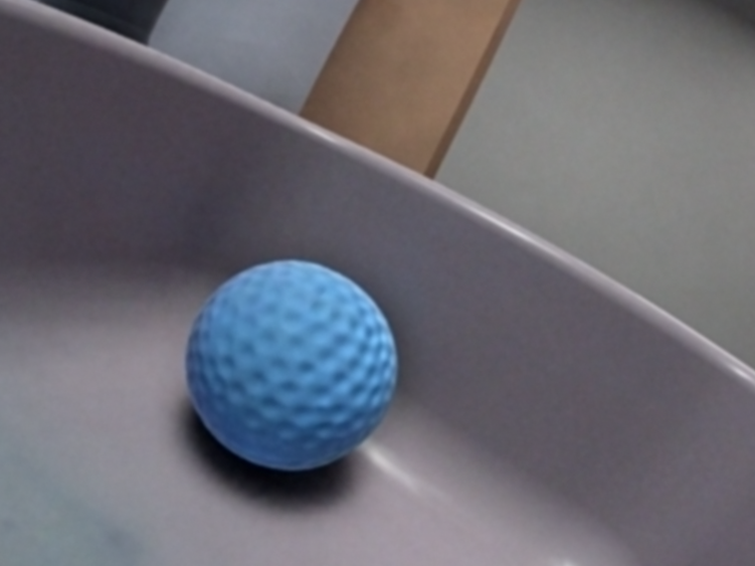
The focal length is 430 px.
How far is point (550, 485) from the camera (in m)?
0.082
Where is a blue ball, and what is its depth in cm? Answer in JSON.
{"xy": [298, 358], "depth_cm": 6.2}
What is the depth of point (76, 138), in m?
0.069
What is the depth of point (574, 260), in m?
0.088
